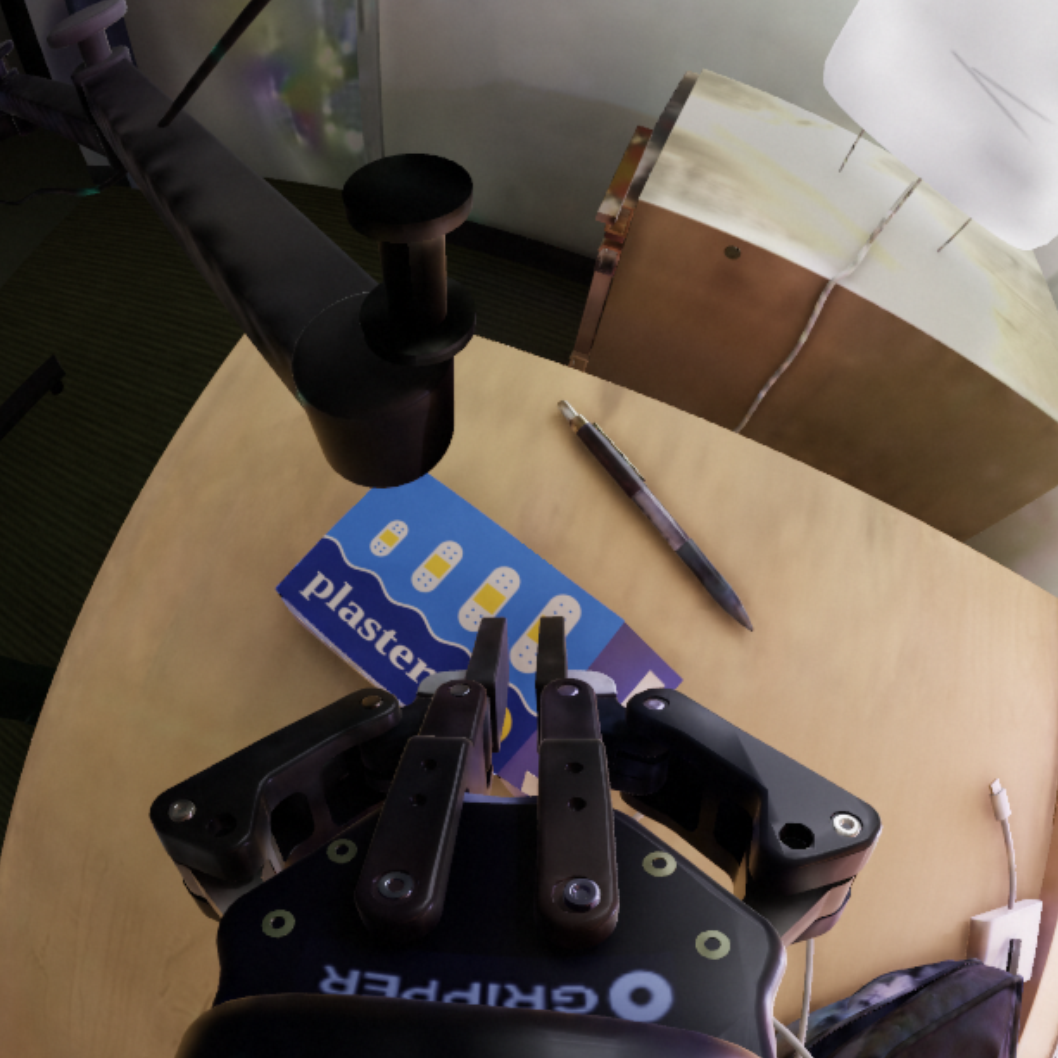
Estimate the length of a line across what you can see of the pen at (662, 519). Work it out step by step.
True size ≈ 13.9 cm
Opposite edges: (562, 400), (754, 628)
Apparent size = sqrt((754 - 562)^2 + (628 - 400)^2) = 298 px
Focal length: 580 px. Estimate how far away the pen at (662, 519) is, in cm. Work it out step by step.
Distance from the camera = focal length * true size / apparent size = 580 * 13.9 / 298 = 27.1 cm
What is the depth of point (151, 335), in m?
1.11
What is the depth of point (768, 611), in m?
0.26
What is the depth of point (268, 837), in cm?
8.7
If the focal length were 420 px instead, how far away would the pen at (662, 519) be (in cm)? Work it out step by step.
Distance from the camera = focal length * true size / apparent size = 420 * 13.9 / 298 = 19.6 cm
